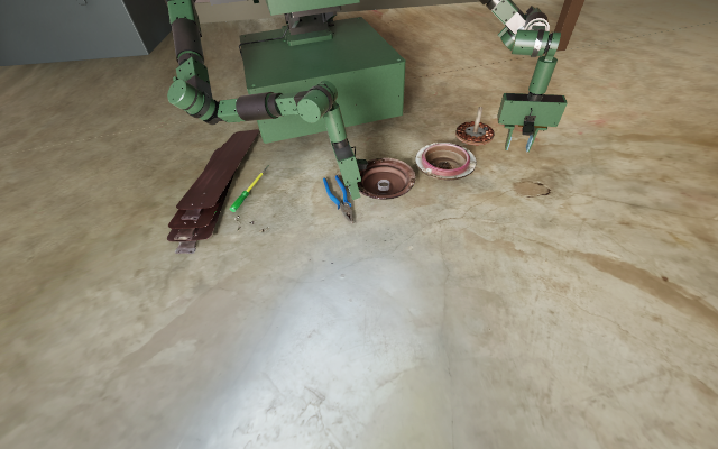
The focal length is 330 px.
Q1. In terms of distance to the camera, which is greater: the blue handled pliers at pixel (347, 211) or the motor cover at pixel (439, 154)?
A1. the motor cover

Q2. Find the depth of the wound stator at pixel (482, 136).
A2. 1147 mm

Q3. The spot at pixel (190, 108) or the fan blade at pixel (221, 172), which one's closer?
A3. the spot at pixel (190, 108)

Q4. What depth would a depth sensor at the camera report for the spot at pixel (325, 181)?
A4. 1062 mm

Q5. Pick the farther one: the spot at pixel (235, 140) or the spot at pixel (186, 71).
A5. the spot at pixel (235, 140)

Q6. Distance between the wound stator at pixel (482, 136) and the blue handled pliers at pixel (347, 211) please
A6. 561 mm

